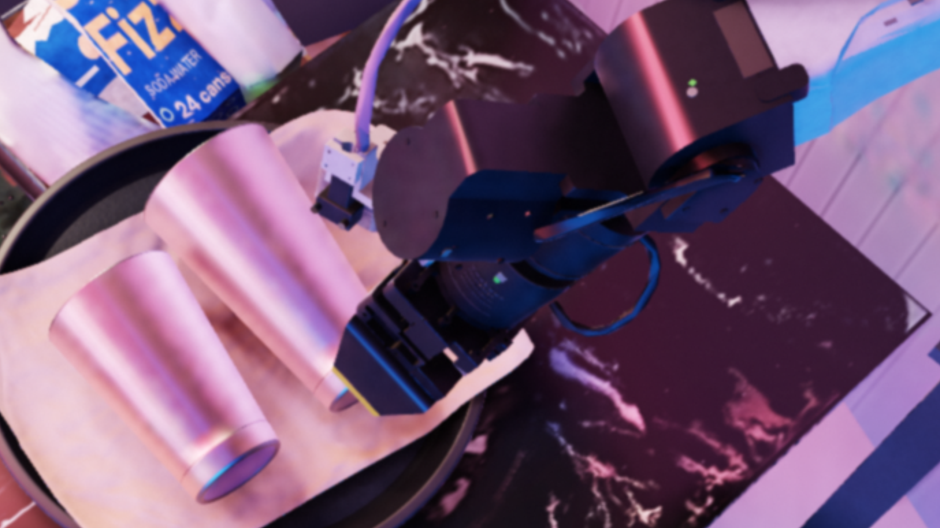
Q: Is the smaller silver shaker tin seen at column 162, row 328's width bigger than 7 in?
A: No.
Q: Need to know how long the smaller silver shaker tin seen at column 162, row 328 is before moving on. I need it in inches.
A: 5.9 in.
Q: What's the distance from my viewpoint to the smaller silver shaker tin seen at column 162, row 328? I need it in inches.
A: 35.0 in.
